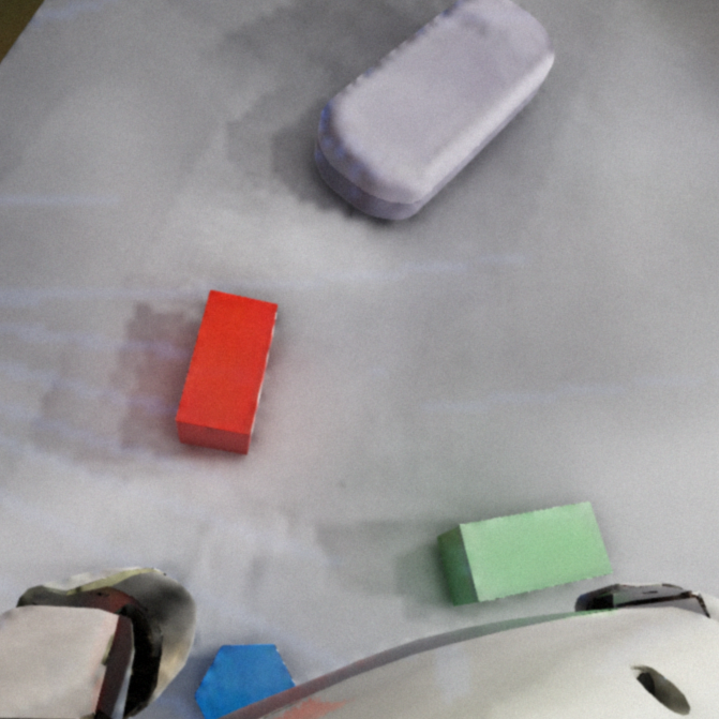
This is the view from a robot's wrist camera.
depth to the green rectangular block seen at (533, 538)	25 cm
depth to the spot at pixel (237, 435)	25 cm
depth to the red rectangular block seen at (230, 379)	25 cm
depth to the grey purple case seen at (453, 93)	33 cm
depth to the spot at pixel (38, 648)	9 cm
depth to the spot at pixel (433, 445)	29 cm
